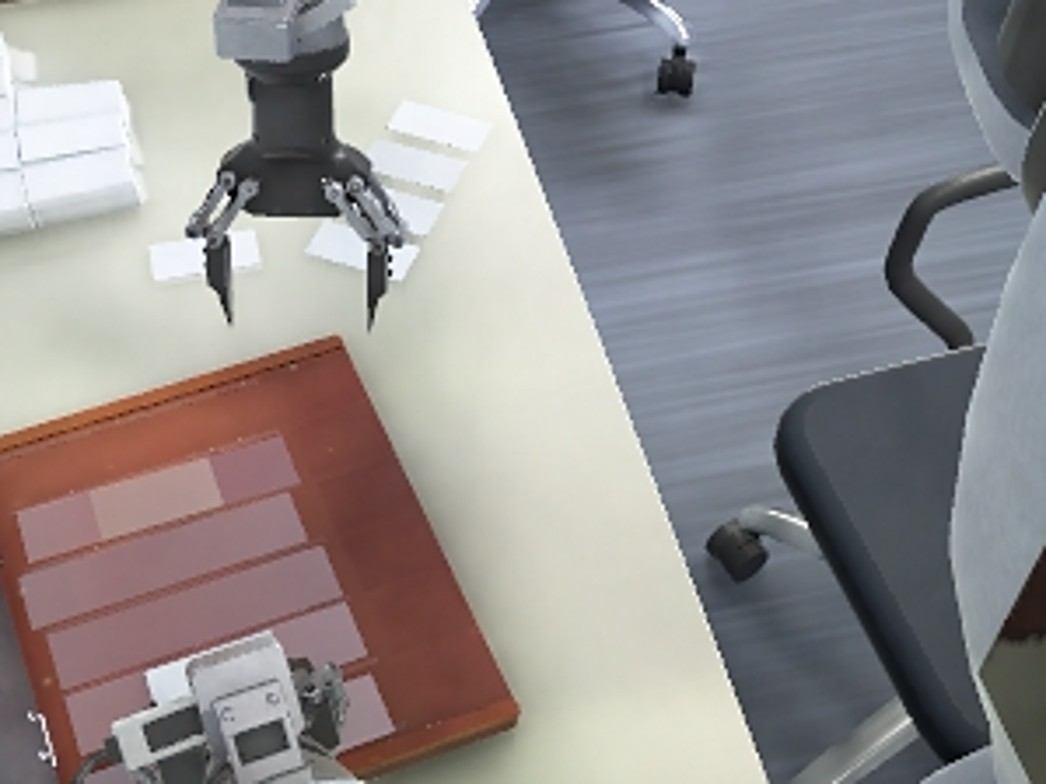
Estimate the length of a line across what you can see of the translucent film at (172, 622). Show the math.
Physical size ≈ 17.0 cm
Edge pixels: (56, 661), (332, 571)
Size in the image = √((332 - 56)² + (661 - 571)²) = 290 px
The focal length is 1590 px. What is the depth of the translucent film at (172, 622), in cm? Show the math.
Depth = focal length · physical size / size in the image = 1590 · 17.0 / 290 = 93.2 cm
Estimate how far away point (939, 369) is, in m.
1.474
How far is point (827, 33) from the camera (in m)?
2.466
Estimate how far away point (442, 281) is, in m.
1.134
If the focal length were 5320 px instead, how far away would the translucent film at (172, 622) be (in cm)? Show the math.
Depth = focal length · physical size / size in the image = 5320 · 17.0 / 290 = 311.9 cm
